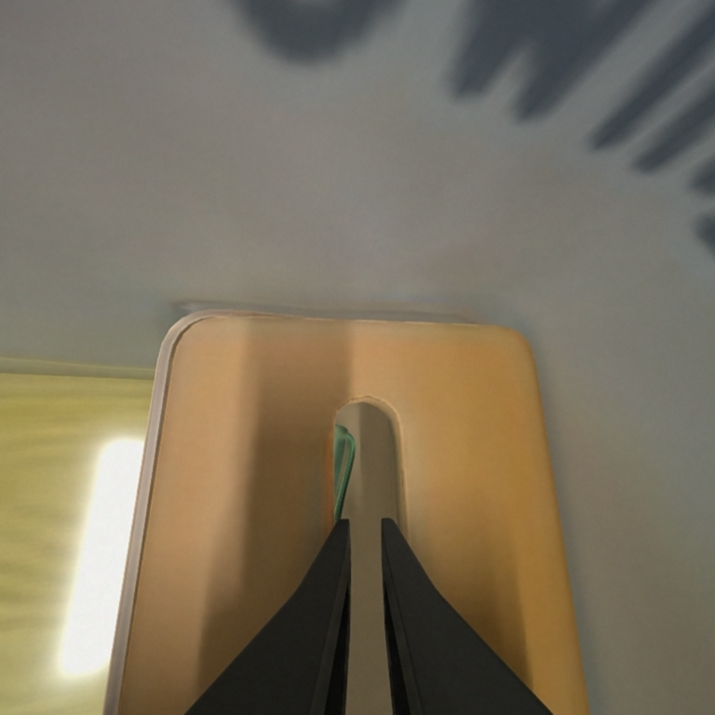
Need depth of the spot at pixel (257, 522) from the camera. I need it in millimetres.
The depth is 92 millimetres.
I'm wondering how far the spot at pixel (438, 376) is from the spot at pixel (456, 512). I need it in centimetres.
roughly 4.0 centimetres
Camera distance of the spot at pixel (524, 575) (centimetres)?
About 10.1 centimetres from the camera.
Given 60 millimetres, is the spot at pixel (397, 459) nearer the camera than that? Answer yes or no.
no
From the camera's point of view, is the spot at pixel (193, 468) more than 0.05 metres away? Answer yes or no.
yes
